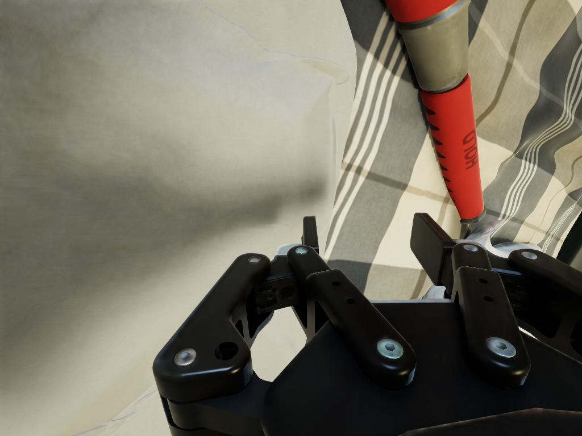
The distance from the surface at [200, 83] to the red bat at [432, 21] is 152 millimeters.
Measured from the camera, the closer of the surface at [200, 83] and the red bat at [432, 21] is the surface at [200, 83].
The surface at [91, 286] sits 146 millimeters from the camera.
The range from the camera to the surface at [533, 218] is 481 millimeters.
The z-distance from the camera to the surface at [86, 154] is 127 millimeters.
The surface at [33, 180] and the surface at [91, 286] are 54 millimeters apart.
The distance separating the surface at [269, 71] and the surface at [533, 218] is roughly 511 millimeters.
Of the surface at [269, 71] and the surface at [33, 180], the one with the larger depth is the surface at [269, 71].
